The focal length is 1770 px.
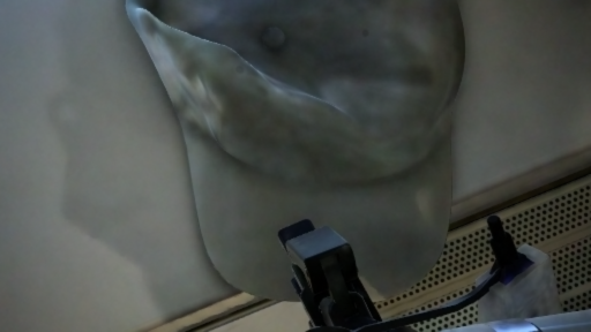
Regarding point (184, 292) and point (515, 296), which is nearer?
point (515, 296)

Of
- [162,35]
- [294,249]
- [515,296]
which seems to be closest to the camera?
[515,296]

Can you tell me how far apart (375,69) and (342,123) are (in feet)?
0.18

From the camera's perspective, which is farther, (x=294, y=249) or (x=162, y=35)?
(x=162, y=35)

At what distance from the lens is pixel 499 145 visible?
115.5cm

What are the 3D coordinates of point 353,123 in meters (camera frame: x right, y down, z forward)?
(0.037, -0.026, 1.110)

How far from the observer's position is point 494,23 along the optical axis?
46.22 inches

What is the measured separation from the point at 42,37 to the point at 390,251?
0.27 m

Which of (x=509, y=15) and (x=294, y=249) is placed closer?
(x=294, y=249)

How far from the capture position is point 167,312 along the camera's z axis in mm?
1126

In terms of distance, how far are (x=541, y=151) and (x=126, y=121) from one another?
272mm

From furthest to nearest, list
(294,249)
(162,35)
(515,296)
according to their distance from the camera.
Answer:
(162,35), (294,249), (515,296)

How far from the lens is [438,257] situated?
3.721 feet

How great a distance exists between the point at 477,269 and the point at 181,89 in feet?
0.99

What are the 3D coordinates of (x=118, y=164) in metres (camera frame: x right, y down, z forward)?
(-0.115, -0.001, 1.148)

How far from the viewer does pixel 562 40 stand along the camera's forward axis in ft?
3.85

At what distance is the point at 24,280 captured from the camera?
3.705 ft

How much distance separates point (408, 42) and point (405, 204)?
10.5 centimetres

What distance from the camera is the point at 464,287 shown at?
51.50 inches

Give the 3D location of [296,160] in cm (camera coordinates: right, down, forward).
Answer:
(0.0, -0.3, 111.7)

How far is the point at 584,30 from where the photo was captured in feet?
3.85

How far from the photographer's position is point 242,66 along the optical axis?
1.10m

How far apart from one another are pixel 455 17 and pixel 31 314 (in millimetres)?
337
